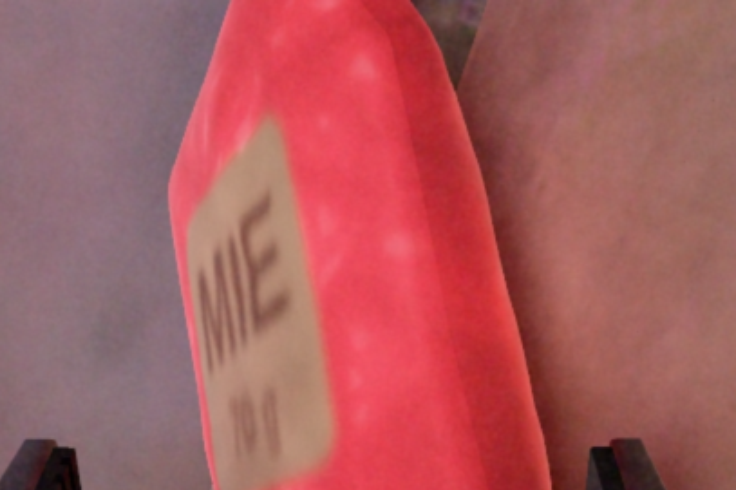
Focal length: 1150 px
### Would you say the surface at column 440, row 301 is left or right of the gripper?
right

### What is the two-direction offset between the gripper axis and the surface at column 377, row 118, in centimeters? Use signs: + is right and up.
[+0.6, +4.2]

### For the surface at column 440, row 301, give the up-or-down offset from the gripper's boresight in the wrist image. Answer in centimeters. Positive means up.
+1.9

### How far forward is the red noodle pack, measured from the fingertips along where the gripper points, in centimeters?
1.1

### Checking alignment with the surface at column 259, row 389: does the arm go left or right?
left

